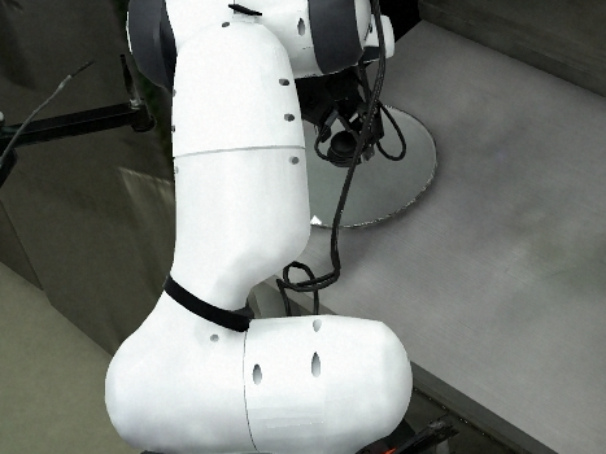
For this image, is pixel column 88, row 274 less than 6 m away from the camera? True or false?
True.

For this image, is pixel column 352, row 84 less than 0.7 m away from the camera? True or false?
False.

For this image, is pixel column 322, row 326 less than 2 m away from the camera? True or false?
True.

For this image, is pixel column 107, row 258 less than 5 m away from the camera? True or false?
True.

For this image, is pixel column 310, row 17 less than 0.8 m away from the camera? True or false?
False.

For this image, is pixel column 107, row 359 less than 4 m away from the camera? True or false?
True.

